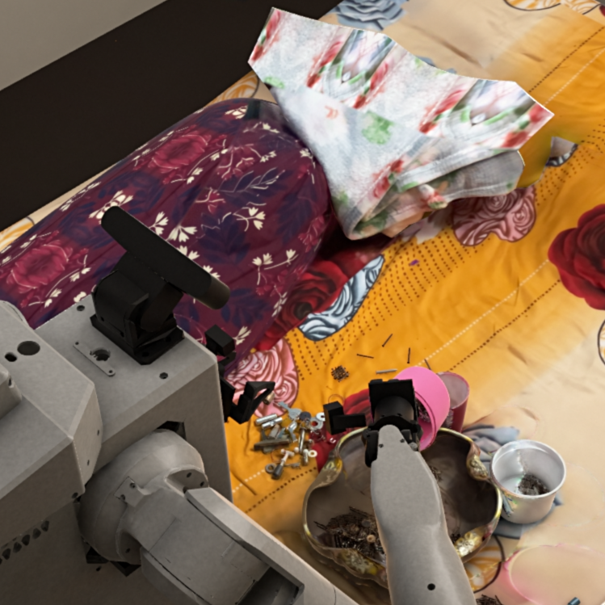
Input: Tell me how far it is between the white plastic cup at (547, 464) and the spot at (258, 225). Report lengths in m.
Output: approximately 0.66 meters
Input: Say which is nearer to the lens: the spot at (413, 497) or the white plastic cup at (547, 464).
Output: the spot at (413, 497)
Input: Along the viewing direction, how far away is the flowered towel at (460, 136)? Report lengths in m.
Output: approximately 2.69 meters
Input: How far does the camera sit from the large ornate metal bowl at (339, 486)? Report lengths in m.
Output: approximately 2.40 meters
